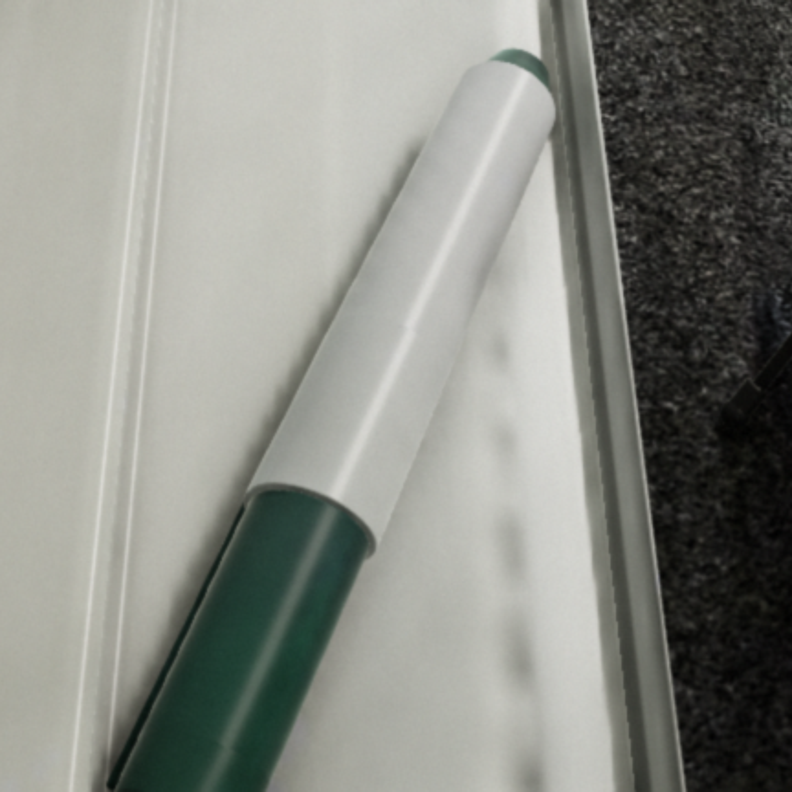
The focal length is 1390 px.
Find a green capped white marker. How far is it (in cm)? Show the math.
Pixel: (362, 374)
Edges: (361, 268), (472, 317)
Apparent size = sqrt((472 - 361)^2 + (317 - 268)^2) = 121 px
Actual size ≈ 1.8 cm
Depth = focal length * actual size / apparent size = 1390 * 1.8 / 121 = 20.7 cm
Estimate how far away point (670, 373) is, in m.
1.075
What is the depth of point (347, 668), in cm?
19.0
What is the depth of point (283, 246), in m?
0.224
